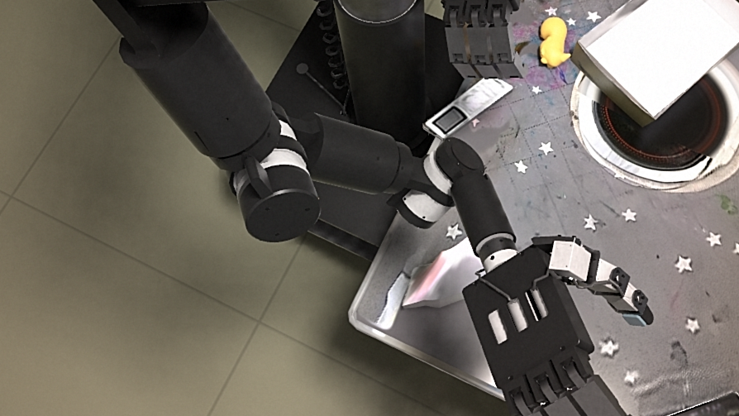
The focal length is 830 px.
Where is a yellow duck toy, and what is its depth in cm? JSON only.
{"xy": [555, 28], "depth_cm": 150.3}
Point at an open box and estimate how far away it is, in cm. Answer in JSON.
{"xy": [618, 57], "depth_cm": 152.1}
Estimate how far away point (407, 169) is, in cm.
95.1
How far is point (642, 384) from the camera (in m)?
1.306
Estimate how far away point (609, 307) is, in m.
1.355
